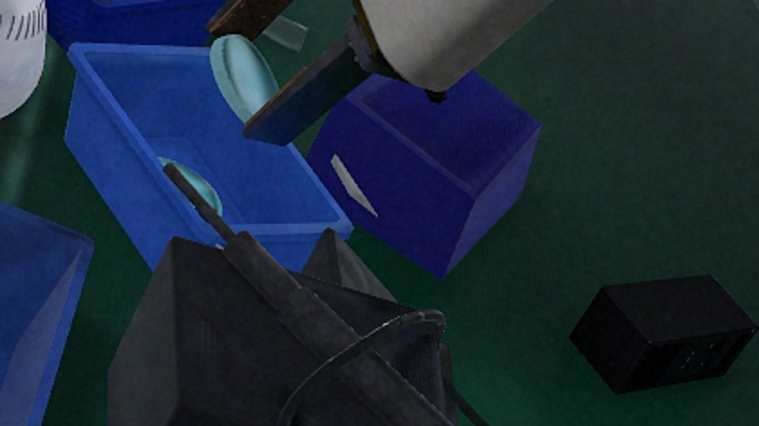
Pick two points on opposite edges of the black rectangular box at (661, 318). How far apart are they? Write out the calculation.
True span ≈ 5.8 cm
Opposite edges: (655, 280), (673, 384)
Span in the image = √((673 − 655)² + (384 − 280)²) = 106 px
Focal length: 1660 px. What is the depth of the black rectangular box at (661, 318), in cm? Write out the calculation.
Depth = focal length × true span / span in the image = 1660 × 5.8 / 106 = 90.8 cm
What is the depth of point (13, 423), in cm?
62.6
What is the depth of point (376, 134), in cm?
87.6
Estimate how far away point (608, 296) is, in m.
0.887
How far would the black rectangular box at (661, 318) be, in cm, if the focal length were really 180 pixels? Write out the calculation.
Depth = focal length × true span / span in the image = 180 × 5.8 / 106 = 9.8 cm
